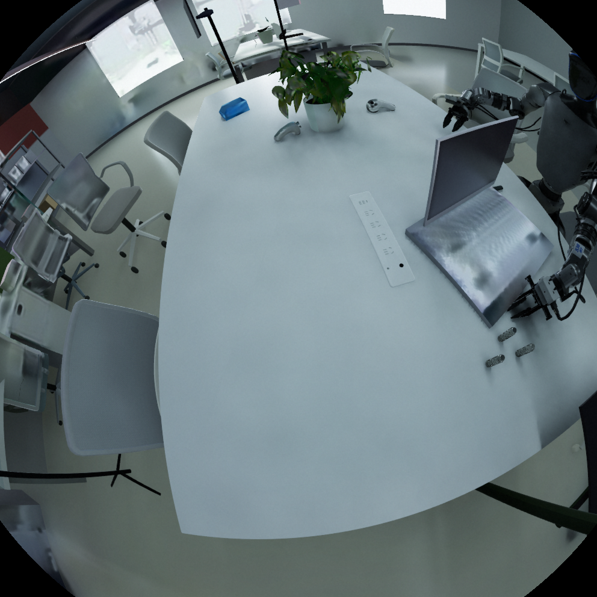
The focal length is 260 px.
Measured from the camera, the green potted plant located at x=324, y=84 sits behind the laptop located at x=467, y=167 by 20.8 cm.
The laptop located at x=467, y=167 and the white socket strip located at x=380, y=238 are 27.2 cm apart.
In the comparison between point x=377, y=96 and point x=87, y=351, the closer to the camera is point x=87, y=351.
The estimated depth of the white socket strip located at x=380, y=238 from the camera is 57.2 cm.
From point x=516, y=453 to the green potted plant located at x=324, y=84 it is 110.8 cm.
